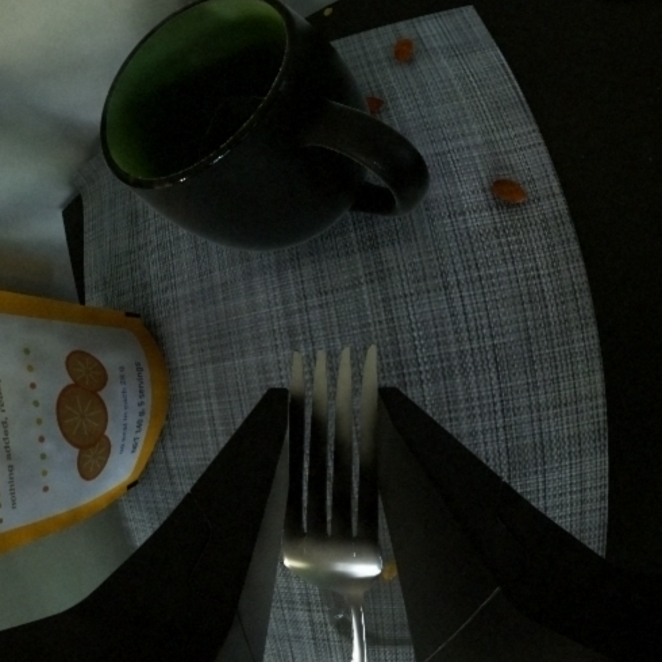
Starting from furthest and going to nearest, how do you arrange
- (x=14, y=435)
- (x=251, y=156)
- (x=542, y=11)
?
(x=542, y=11), (x=14, y=435), (x=251, y=156)

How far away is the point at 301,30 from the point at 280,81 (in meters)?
0.025

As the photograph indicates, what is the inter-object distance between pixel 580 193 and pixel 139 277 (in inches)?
10.85

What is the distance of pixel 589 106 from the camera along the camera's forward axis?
16.7cm

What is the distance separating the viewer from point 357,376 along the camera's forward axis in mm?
204

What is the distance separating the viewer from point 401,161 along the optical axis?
10.8cm

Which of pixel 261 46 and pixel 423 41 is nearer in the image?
pixel 261 46

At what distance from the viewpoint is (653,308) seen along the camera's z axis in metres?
0.158

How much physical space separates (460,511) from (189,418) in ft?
0.718

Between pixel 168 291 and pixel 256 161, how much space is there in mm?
156

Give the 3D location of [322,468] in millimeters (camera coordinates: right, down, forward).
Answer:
(-1, 28, 77)

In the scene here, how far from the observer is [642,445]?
15.7 cm

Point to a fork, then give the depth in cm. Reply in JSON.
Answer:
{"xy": [328, 559], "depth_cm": 7.5}

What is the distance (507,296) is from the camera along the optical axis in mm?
182

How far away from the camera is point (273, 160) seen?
0.378 feet

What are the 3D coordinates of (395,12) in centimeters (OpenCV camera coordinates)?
(4.8, -20.8, 20.1)

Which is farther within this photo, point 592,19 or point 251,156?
point 592,19

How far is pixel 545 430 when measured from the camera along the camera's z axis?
0.570 ft
